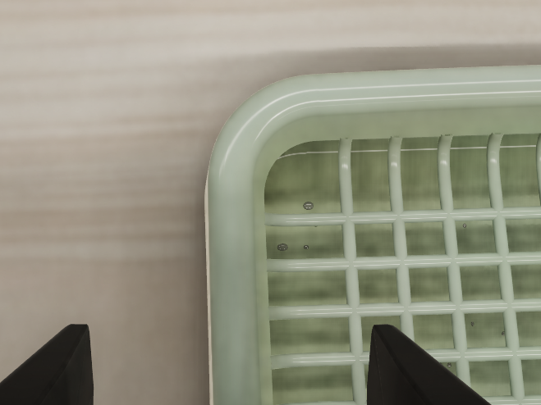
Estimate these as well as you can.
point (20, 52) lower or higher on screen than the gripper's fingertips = Higher.
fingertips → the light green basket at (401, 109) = 6 cm.
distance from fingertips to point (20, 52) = 10 cm.
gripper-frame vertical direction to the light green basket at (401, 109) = Up.
